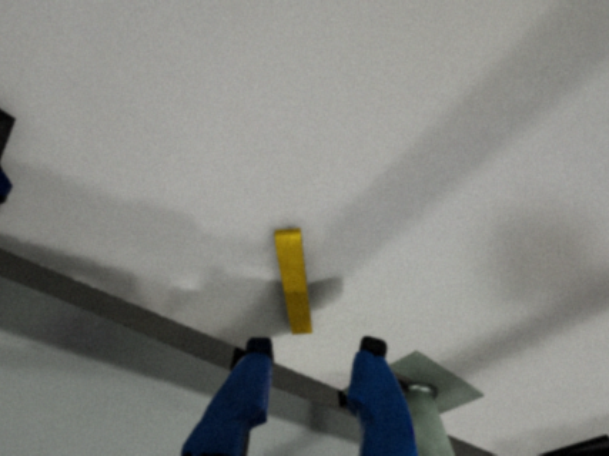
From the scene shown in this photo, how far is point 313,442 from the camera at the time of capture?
287mm

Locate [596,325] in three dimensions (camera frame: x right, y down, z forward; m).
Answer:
(0.206, 0.069, 0.180)

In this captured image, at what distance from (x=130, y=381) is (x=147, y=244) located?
0.147 m

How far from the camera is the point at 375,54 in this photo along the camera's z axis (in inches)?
3.69

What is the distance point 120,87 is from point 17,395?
282 mm

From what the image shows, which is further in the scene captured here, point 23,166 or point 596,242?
point 596,242

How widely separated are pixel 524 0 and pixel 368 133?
63 millimetres

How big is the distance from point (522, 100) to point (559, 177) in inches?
1.81

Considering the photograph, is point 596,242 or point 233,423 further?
point 596,242

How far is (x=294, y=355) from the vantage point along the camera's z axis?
0.196 m

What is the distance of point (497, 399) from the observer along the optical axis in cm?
23.9

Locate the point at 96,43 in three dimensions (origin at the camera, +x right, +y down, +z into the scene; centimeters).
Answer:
(-7.2, -6.4, 9.2)

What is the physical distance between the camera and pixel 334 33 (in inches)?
3.56

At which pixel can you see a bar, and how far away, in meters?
[290, 262], 0.135 meters

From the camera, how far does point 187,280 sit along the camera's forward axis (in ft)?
0.503

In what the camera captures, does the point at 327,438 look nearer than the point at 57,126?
No

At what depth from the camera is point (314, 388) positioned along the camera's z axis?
169.2 centimetres

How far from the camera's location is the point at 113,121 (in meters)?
0.106
